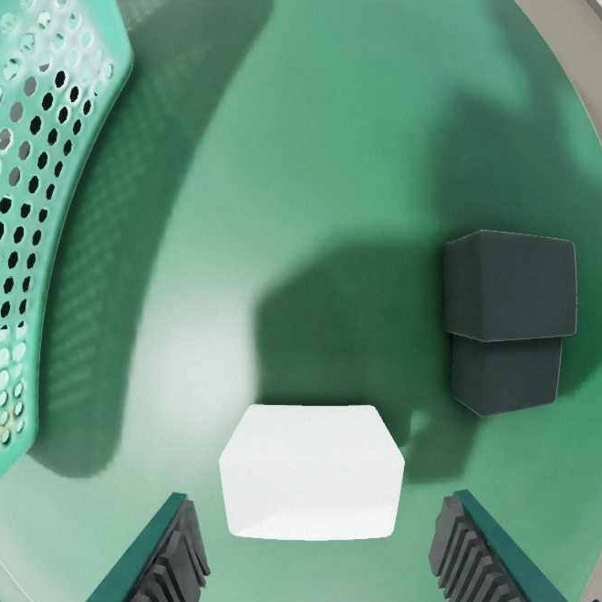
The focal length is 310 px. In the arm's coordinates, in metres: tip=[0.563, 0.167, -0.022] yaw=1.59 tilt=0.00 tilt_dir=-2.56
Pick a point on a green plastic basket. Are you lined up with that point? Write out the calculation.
Green plastic basket: pixel (7, 357)
Where the gripper would land: (320, 517)
Error right in the picture ≈ -0.132 m
Error up in the picture ≈ 0.040 m
Picture right, in the arm's axes = (cos(yaw), sin(yaw)) = (cos(1.59), sin(1.59)) = (-0.019, 1.000)
Picture up, in the arm's axes = (-sin(yaw), cos(yaw)) = (-1.000, -0.019)
Move = error right × picture right + error up × picture up = -0.132 × (-0.019, 1.000) + 0.040 × (-1.000, -0.019) = (-0.037, -0.133) m
Goal = tip + move = (0.563, 0.167) + (-0.037, -0.133) = (0.526, 0.034) m
Distance to move = √((-0.037)² + (-0.133)²) = 0.138 m
Lined up (within 0.02 m)? 0.138 ≥ 0.02, so no
